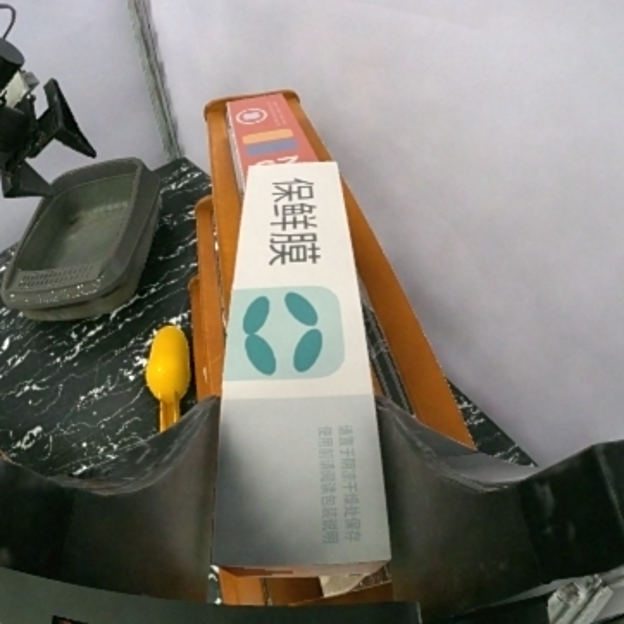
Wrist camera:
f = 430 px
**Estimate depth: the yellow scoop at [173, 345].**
It's 0.555 meters away.

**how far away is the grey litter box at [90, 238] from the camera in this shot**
0.783 meters or so.

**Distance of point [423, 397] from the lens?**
Maybe 0.199 meters.

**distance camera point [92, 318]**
About 0.643 meters from the camera.

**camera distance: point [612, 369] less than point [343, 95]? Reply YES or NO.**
YES

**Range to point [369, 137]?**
Depth: 0.465 meters.

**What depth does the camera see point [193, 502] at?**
Roughly 0.096 meters from the viewpoint.

